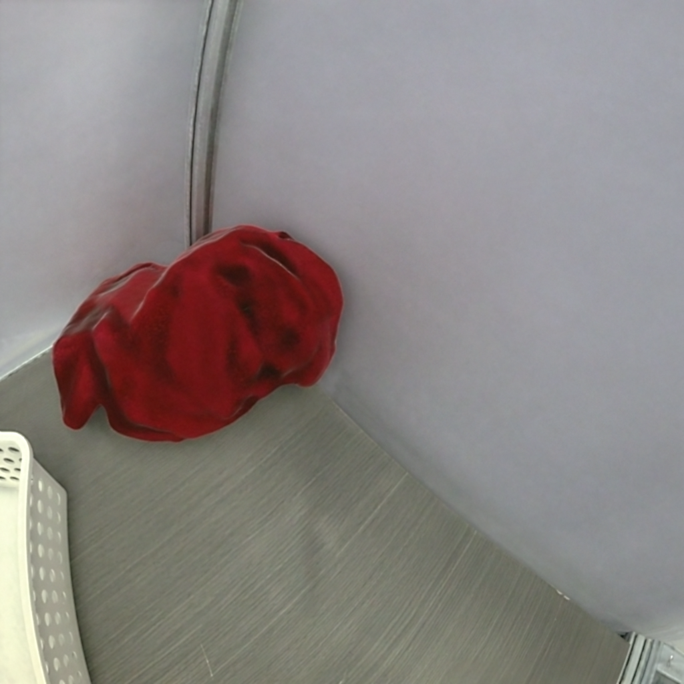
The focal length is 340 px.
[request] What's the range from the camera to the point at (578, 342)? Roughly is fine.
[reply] Around 16 cm
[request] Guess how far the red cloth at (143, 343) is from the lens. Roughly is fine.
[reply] Around 21 cm
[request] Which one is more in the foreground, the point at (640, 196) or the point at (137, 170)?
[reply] The point at (640, 196)
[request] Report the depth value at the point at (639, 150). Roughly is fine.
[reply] Around 10 cm
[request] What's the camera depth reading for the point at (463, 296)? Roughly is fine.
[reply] Around 20 cm
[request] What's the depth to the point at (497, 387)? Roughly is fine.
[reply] Around 21 cm
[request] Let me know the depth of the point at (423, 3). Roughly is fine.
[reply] Around 12 cm
